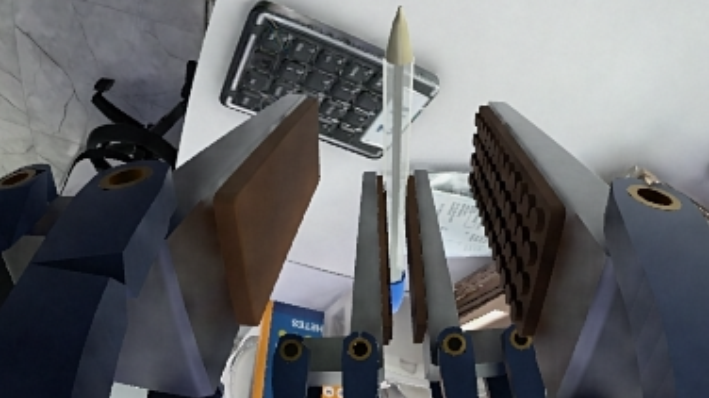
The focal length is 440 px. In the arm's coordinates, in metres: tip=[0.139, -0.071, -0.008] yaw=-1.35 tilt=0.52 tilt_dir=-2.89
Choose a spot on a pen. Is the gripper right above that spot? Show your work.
Pen: at (396, 116)
Where the gripper would land: (396, 88)
Offset right in the image ≈ 0.000 m
Offset up in the image ≈ -0.009 m
Image right, in the arm's axes = (cos(yaw), sin(yaw)) = (cos(-1.35), sin(-1.35)) = (0.219, -0.976)
Image up, in the arm's axes = (-sin(yaw), cos(yaw)) = (0.976, 0.219)
Move = offset right × image right + offset up × image up = 0.000 × (0.219, -0.976) + (-0.009) × (0.976, 0.219) = (-0.009, -0.002) m
Goal = tip + move = (0.139, -0.071) + (-0.009, -0.002) = (0.130, -0.073) m
Length of the move = √((-0.009)² + (-0.002)²) = 0.009 m
Lined up (within 0.02 m)? 0.009 < 0.02, so yes
